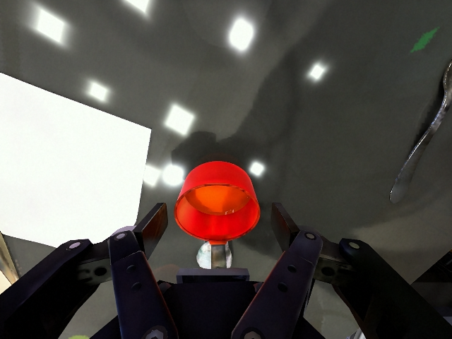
To aim the arm at the red measuring cup at pixel column 211, row 208, jog it 0.010 m to the left and 0.017 m down.
To aim the arm at the spot at pixel column 5, row 260, jog it 0.259 m to the left and 0.086 m down.
To aim the arm at the spot at pixel column 28, row 160, jog it 0.188 m to the left and 0.037 m up.
To aim the arm at the spot at pixel column 91, row 184, jog it 0.134 m to the left and 0.011 m up.
The side offset from the fingertips to the metal utensil at pixel column 400, row 191 works out to 0.201 m to the right.
In this image, the depth of the red measuring cup at pixel column 211, row 208 is roughly 0.168 m.
